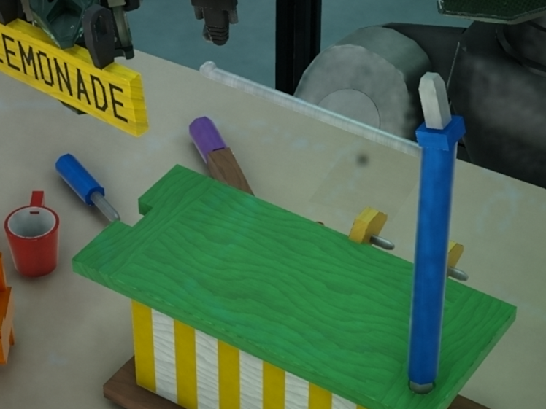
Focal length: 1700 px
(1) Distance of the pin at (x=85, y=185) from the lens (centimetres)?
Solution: 91.2
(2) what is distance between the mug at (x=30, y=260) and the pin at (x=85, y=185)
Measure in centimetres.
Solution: 6.6
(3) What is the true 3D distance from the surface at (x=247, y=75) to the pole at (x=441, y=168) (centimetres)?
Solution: 171.9
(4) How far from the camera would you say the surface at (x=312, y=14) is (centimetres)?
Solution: 195.5
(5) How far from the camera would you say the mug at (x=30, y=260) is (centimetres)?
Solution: 86.3
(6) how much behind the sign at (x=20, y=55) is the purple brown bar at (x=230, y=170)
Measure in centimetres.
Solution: 18.8
